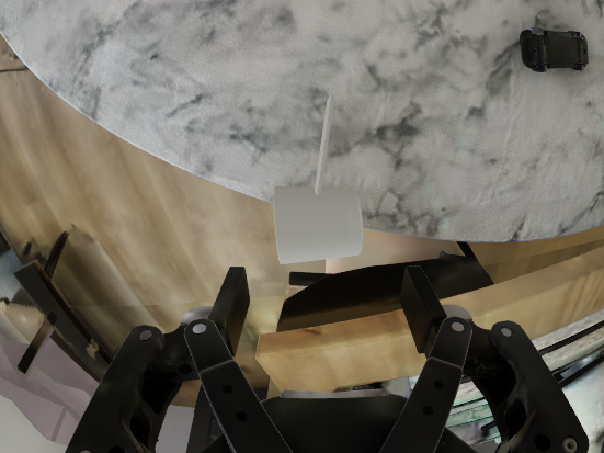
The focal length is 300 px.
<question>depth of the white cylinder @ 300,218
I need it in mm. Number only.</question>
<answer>167</answer>
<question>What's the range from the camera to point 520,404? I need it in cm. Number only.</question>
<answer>6.7</answer>
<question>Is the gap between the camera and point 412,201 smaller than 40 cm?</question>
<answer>yes</answer>
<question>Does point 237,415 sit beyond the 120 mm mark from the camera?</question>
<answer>no</answer>
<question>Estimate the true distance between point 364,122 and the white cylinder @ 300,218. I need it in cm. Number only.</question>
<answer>7.2</answer>
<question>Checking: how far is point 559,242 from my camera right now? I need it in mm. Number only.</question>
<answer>1057</answer>
